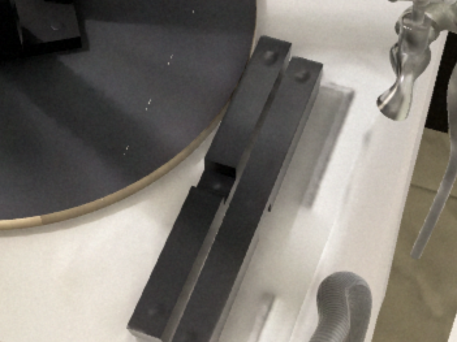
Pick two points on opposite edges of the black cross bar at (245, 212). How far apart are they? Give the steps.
True size ~ 2.8 cm
Edges: (229, 206), (262, 220)
Size in the image = sqrt((262 - 229)**2 + (220 - 206)**2) = 36 px
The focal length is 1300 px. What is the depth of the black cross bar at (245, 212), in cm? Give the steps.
Distance = focal length * true size / size in the image = 1300 * 2.8 / 36 = 101.1 cm
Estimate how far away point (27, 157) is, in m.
1.022
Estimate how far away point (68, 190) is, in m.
1.008
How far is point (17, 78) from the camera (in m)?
1.058
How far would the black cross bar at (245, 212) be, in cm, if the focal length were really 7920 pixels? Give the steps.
Distance = focal length * true size / size in the image = 7920 * 2.8 / 36 = 616.0 cm
